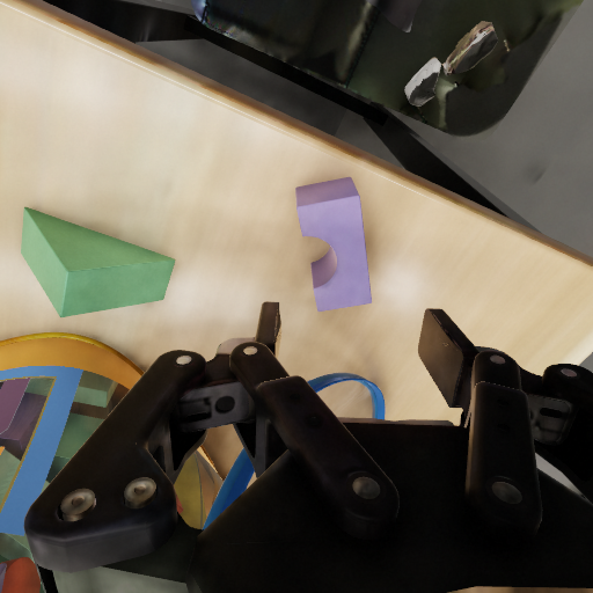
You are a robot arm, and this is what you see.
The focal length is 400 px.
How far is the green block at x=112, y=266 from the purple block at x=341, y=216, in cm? I'd say 14.6 centimeters.
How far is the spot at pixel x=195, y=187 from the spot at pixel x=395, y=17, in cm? I'd say 55.2 centimeters.
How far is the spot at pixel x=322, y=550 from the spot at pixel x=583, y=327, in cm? I'd say 34.7 centimeters.
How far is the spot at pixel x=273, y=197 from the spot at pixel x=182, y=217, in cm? I'd say 6.4 centimeters.
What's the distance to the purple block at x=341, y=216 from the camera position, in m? Depth: 0.234 meters.
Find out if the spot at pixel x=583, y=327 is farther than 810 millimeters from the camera No.
